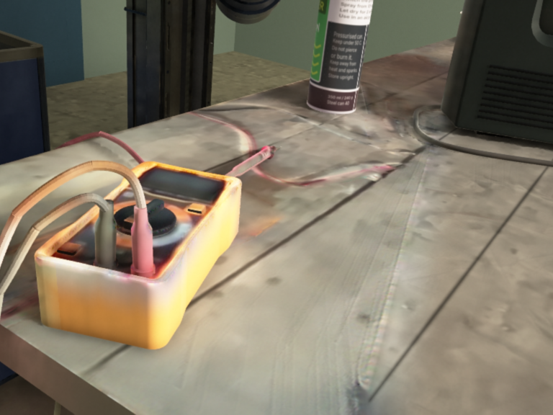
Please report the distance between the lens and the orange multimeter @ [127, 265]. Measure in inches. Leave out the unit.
11.2
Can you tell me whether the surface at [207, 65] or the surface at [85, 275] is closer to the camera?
surface at [85, 275]
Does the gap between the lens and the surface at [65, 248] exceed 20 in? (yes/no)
no
